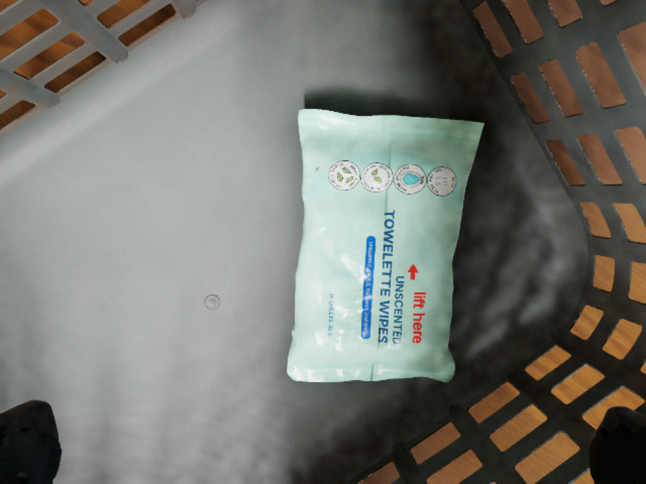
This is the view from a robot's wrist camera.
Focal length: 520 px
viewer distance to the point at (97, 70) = 22.6 cm
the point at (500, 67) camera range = 24.4 cm
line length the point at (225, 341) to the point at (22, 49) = 15.7 cm
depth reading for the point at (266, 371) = 27.2 cm
